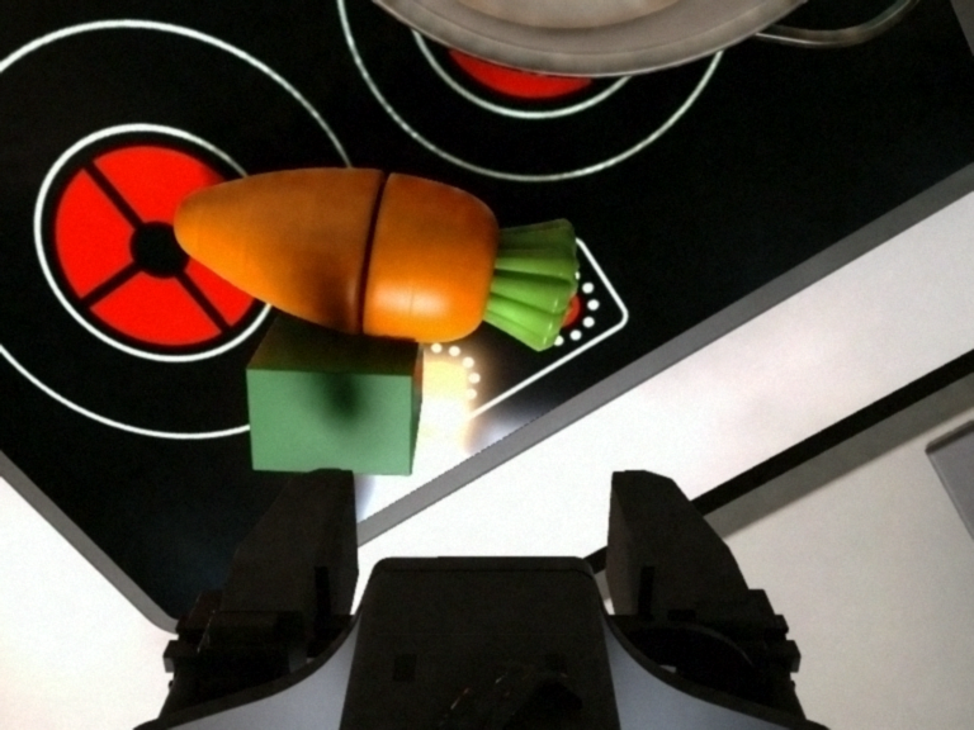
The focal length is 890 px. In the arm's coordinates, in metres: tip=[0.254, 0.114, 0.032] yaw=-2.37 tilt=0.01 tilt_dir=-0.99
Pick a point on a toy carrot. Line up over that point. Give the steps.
Toy carrot: pixel (310, 223)
Going straight down, the gripper lands at: (483, 387)
Gap right in the image ≈ -0.036 m
Gap up in the image ≈ 0.055 m
Image right, in the arm's axes = (cos(yaw), sin(yaw)) = (cos(-2.37), sin(-2.37)) = (-0.717, -0.697)
Image up, in the arm's axes = (-sin(yaw), cos(yaw)) = (0.697, -0.717)
Move = gap right × image right + gap up × image up = -0.036 × (-0.717, -0.697) + 0.055 × (0.697, -0.717) = (0.064, -0.014) m
New position = tip + move = (0.254, 0.114) + (0.064, -0.014) = (0.318, 0.100) m
Length of the move = √(0.064² + (-0.014)²) = 0.066 m
Already lined up (within 0.02 m)? 0.066 ≥ 0.02, so no
